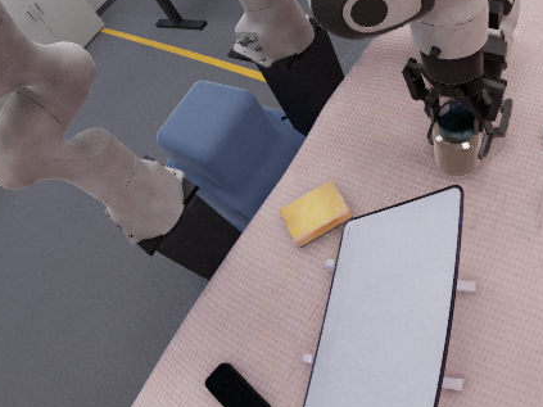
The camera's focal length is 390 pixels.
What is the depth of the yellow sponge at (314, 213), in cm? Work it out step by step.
Actual span ≈ 9.9 cm
Edge pixels: (288, 229), (342, 198)
Apparent span = √((342 - 288)² + (229 - 198)²) = 62 px
Depth = focal length · actual span / apparent span = 390 · 9.9 / 62 = 62.3 cm
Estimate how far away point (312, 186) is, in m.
0.679
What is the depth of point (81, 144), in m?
0.558
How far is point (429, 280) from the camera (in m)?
0.382
